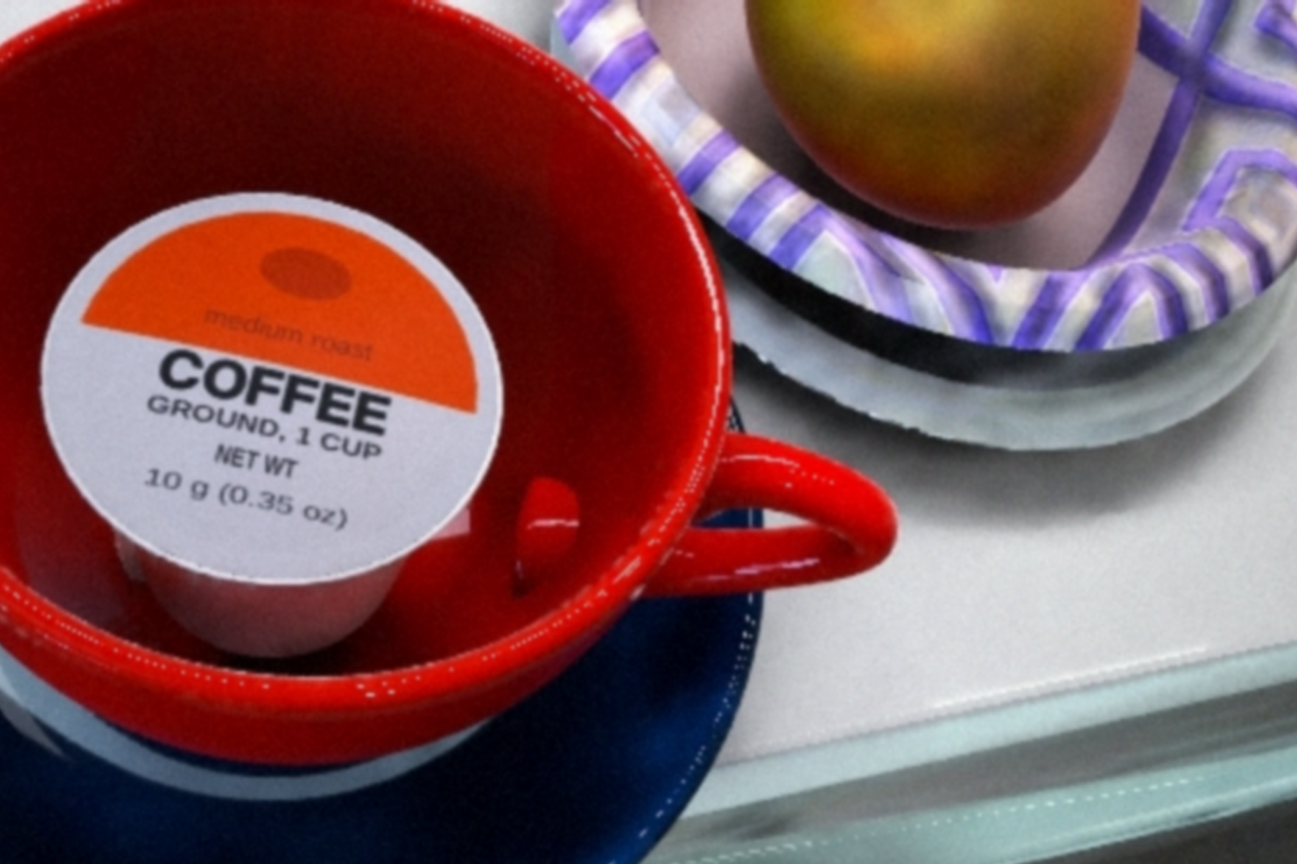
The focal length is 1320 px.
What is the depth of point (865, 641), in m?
0.21
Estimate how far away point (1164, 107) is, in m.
0.26
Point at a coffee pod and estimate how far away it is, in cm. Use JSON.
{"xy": [230, 451], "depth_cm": 13.9}
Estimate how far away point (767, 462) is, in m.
0.15
